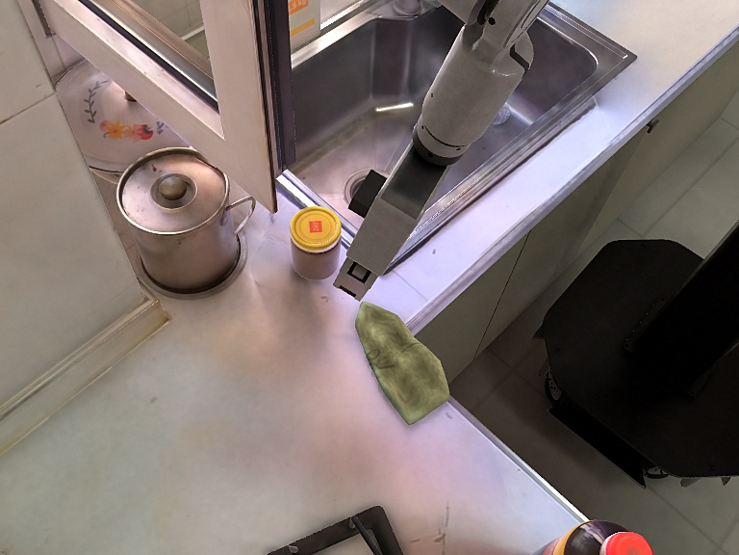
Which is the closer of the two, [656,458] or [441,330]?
[441,330]

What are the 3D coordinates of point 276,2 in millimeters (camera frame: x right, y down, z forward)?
(-82, -242, 621)

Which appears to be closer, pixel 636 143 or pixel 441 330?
pixel 441 330

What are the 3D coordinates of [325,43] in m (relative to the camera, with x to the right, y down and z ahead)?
(-0.076, -0.403, 1.218)

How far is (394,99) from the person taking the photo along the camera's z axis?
142.2cm

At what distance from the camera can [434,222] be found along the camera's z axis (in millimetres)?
1025

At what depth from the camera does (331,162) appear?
135.5cm

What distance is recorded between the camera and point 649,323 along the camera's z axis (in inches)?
62.12

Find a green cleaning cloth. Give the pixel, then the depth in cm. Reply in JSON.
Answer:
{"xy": [403, 379], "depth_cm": 88.2}

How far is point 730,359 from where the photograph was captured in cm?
155.6

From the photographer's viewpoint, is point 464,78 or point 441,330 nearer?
point 464,78

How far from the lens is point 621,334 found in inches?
61.90

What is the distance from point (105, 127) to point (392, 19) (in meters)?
0.583

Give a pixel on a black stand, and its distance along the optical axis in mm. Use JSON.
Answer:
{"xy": [304, 546], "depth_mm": 779}

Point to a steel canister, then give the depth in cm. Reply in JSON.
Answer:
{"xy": [216, 245], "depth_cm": 89.3}

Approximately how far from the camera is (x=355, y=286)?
73.7 cm

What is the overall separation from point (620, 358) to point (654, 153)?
1.932 ft

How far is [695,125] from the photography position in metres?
2.015

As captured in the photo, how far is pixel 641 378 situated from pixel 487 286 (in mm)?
497

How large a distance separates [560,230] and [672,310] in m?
0.267
